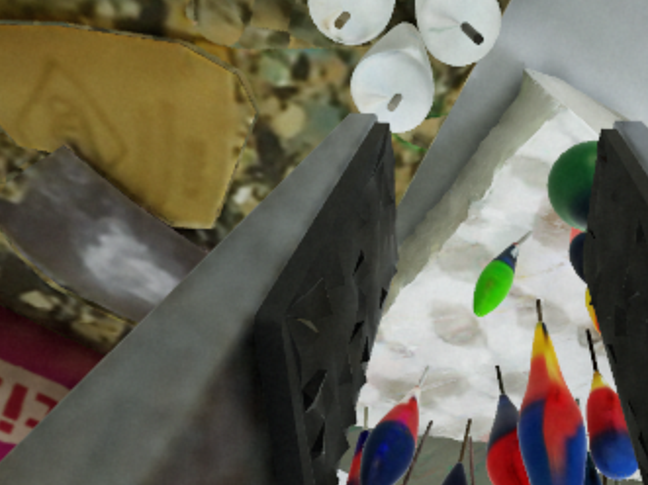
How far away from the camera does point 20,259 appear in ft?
0.80

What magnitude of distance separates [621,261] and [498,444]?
0.409ft

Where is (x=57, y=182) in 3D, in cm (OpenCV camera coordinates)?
(-8.4, -2.2, 21.2)

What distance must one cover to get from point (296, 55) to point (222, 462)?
148 millimetres

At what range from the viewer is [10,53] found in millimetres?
192

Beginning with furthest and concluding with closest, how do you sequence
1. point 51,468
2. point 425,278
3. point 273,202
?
point 425,278, point 273,202, point 51,468

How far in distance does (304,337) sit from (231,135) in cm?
15.2

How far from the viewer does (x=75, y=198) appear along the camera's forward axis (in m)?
0.21

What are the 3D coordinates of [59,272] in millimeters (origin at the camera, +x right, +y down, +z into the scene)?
(-92, 9, 238)

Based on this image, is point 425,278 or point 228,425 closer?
point 228,425

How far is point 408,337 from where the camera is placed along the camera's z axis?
21.8 cm

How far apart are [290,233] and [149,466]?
0.02m

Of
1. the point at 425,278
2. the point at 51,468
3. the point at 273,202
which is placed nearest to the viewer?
the point at 51,468

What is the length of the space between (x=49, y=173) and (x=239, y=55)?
0.08 metres

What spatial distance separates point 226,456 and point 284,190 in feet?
0.08

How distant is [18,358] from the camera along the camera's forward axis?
0.23 m

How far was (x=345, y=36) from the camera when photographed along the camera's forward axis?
0.335 feet

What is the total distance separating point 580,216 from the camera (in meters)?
0.10

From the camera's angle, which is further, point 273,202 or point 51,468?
point 273,202

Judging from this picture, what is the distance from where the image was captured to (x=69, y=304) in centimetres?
25.0

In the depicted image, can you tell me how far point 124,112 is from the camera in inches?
7.55

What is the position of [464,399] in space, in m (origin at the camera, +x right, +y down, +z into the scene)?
(0.064, 0.068, 0.229)
